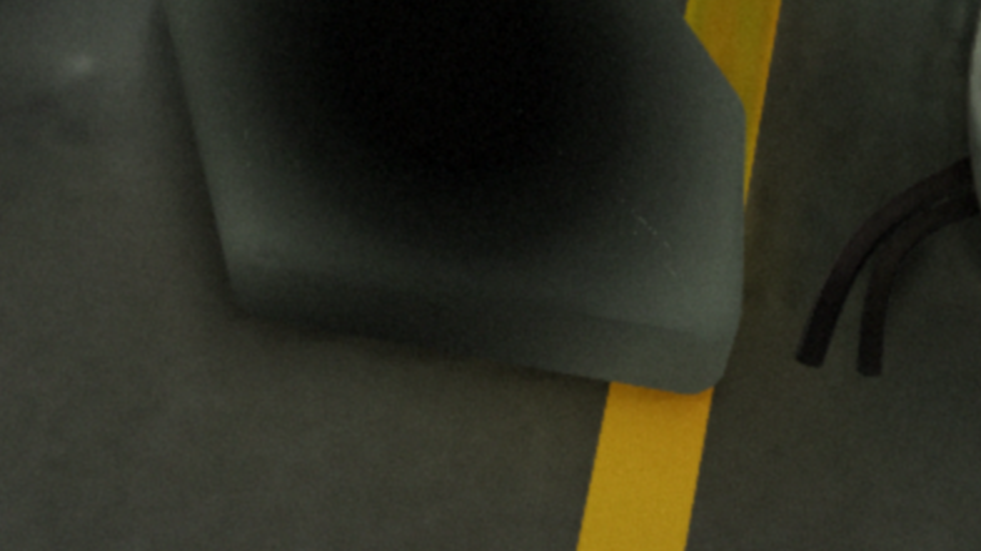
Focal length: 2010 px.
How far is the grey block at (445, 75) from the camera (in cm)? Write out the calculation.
Physical span ~ 22.8 cm
Opposite edges: (169, 26), (746, 129)
Apparent span = sqrt((746 - 169)**2 + (129 - 26)**2) = 586 px
Depth = focal length * physical span / apparent span = 2010 * 22.8 / 586 = 78.2 cm
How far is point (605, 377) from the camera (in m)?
0.78
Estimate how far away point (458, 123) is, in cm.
76.9
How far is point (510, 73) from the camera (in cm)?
77.9
